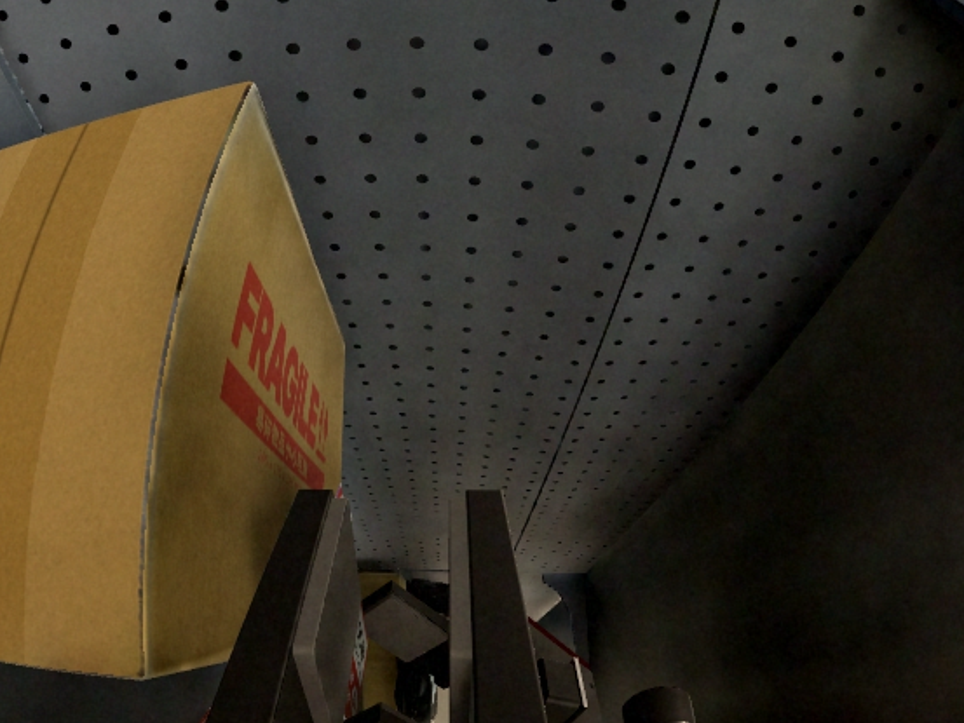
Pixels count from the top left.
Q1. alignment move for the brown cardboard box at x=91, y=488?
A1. Left by 7.4 centimeters, up by 0.6 centimeters.

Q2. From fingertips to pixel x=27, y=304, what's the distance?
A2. 13.0 centimeters.

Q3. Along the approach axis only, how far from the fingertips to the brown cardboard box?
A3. 1.1 centimeters.

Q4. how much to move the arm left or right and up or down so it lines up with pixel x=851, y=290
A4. Right by 25.1 centimeters, up by 1.1 centimeters.

